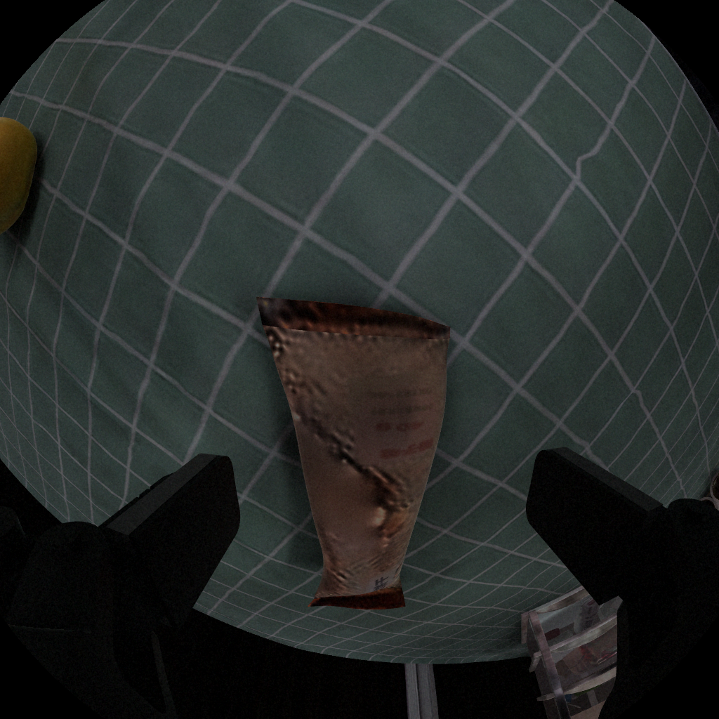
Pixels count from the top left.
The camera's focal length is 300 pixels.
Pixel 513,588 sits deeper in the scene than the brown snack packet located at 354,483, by 10.1 centimetres.
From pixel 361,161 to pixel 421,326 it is 6.6 centimetres.
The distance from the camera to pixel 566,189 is 9.8 centimetres.
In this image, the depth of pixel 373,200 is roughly 10.3 centimetres.
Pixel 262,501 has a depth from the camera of 16.1 centimetres.
